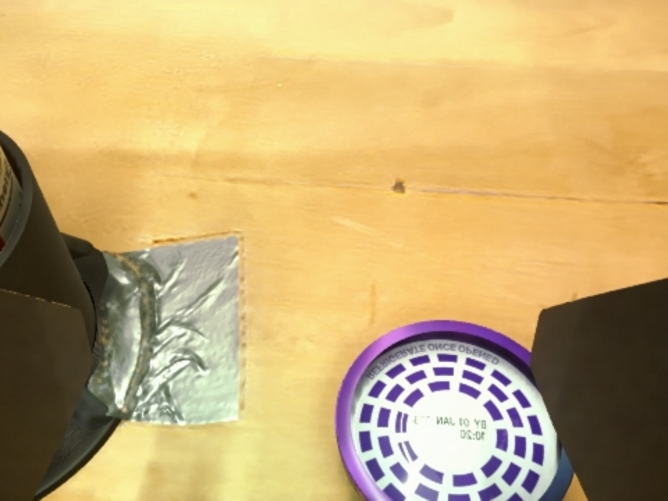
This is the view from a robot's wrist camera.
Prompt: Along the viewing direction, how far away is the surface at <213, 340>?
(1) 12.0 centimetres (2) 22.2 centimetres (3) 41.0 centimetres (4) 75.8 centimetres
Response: (2)

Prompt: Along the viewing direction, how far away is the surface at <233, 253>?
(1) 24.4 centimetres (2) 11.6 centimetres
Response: (1)

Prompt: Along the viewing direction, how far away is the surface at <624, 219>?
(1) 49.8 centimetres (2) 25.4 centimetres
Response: (2)

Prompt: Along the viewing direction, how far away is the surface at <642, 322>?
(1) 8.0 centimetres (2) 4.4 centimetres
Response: (1)

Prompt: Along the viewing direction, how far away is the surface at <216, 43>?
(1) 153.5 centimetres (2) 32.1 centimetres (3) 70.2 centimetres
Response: (2)

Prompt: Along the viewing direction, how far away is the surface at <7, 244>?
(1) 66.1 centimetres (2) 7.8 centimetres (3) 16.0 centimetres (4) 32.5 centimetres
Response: (3)

